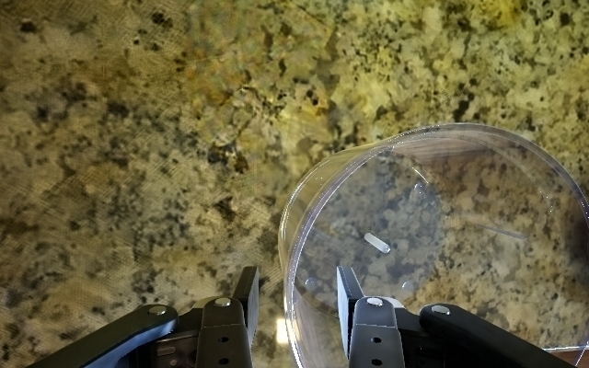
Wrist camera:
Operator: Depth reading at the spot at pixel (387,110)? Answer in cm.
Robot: approx. 24.9 centimeters
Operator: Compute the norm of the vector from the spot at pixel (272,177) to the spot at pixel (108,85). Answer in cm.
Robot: approx. 11.0 centimeters
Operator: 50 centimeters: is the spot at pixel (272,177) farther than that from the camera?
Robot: nope
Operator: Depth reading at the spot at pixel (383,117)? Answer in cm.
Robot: approx. 24.9 centimeters
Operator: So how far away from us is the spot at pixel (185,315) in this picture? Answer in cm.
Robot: approx. 12.1 centimeters
